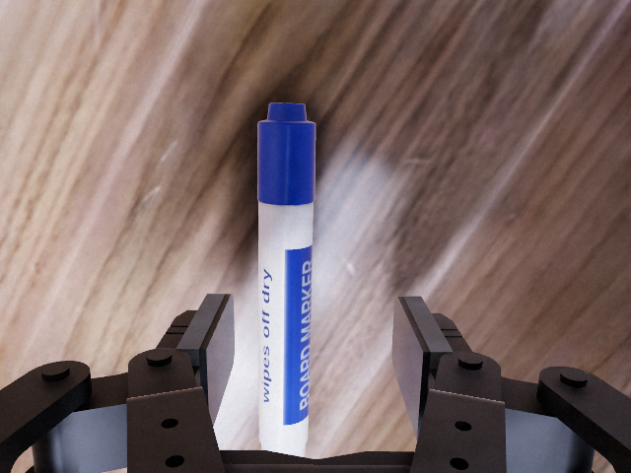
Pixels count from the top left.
Query: Is the surface at (429, 470) further back in the scene than the surface at (503, 142)? Yes or no?
Result: No.
Query: Given 3.5 centimeters, is the surface at (456, 452) nearer the camera than that? Yes or no?
Result: No.
Query: Checking: how far is the surface at (464, 327) from my camera right now?
Result: Depth: 18.4 centimeters.
